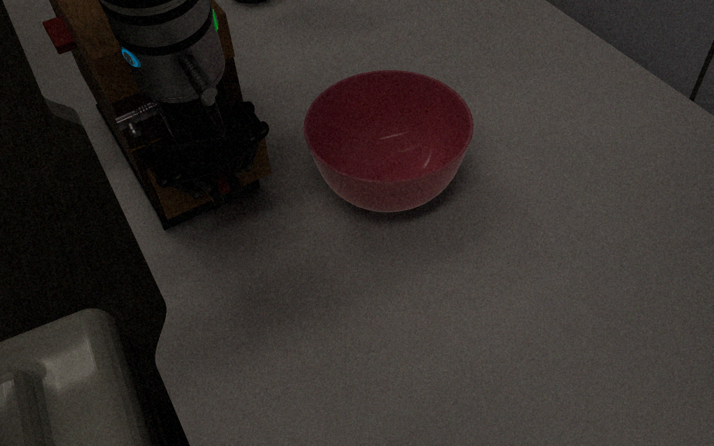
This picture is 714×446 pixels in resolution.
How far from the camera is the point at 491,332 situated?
546mm

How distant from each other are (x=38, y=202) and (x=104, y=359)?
0.821m

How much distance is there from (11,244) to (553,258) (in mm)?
1419

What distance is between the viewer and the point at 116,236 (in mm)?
1608

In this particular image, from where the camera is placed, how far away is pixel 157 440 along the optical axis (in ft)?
3.388

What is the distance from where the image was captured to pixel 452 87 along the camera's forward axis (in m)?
0.751

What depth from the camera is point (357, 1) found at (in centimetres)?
87.4

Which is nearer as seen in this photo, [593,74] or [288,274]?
[288,274]

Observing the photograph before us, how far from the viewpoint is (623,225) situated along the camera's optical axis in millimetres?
612

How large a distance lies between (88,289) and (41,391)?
1.776ft

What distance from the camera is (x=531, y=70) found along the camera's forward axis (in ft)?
2.511

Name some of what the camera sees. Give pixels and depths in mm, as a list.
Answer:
- pink bowl (365, 120): 665 mm

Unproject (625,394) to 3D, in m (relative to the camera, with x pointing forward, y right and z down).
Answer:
(0.506, 0.202, 0.129)

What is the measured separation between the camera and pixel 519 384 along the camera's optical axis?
515mm

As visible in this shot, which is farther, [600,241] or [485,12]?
[485,12]

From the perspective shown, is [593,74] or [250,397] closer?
[250,397]

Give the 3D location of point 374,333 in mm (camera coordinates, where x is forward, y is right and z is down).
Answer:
(550, 14, 90)

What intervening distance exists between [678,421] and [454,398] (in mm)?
162
